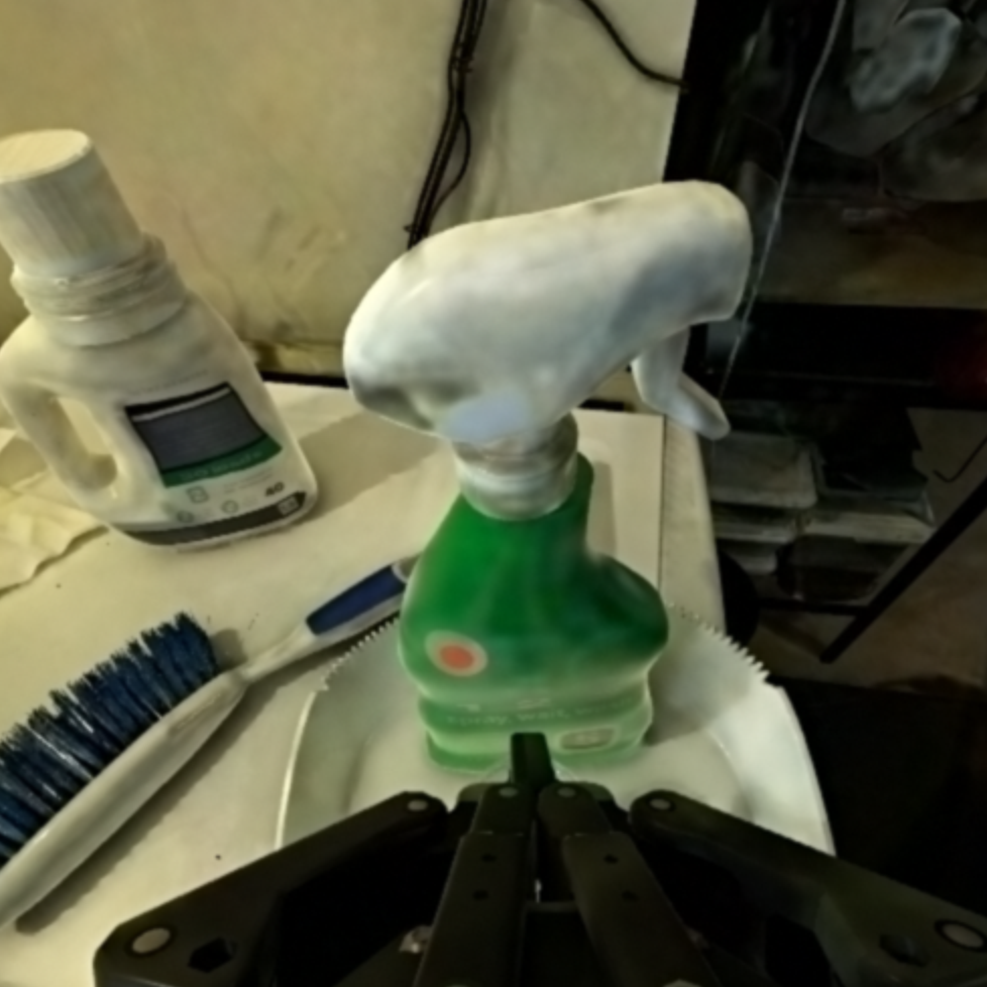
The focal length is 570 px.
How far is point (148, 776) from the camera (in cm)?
29.4
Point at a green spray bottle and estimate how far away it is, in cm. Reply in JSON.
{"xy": [479, 594], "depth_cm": 17.7}
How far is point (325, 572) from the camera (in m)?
0.396
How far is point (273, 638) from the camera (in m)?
0.367
